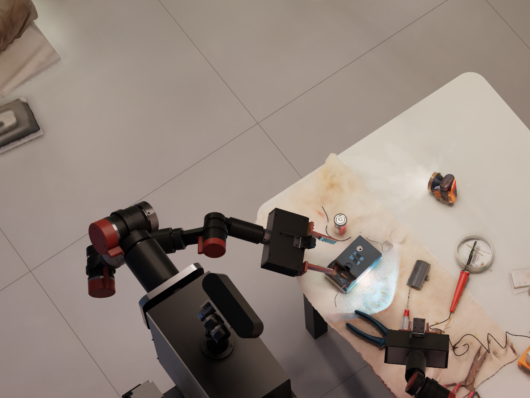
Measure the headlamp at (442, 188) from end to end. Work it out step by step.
Actual span ≈ 7.0 cm
Endpoints: (427, 186), (456, 190)
Span in pixels = √((456 − 427)² + (190 − 186)²) = 29 px
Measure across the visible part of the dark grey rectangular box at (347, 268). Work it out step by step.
Actual span ≈ 13.1 cm
Endpoints: (333, 283), (372, 245)
Span in pixels = √((372 − 333)² + (283 − 245)²) = 54 px
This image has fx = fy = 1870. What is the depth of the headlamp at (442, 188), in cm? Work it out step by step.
Depth = focal length × actual span / span in pixels = 1870 × 7.0 / 29 = 451.4 cm
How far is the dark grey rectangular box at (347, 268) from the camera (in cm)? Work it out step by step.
Depth = focal length × actual span / span in pixels = 1870 × 13.1 / 54 = 453.6 cm
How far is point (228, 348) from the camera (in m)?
3.818
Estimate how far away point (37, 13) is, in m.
5.660
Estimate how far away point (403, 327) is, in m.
4.415
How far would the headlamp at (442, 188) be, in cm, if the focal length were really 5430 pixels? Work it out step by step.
Depth = focal length × actual span / span in pixels = 5430 × 7.0 / 29 = 1310.7 cm
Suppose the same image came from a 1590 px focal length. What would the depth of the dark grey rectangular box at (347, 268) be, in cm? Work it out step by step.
Depth = focal length × actual span / span in pixels = 1590 × 13.1 / 54 = 385.7 cm
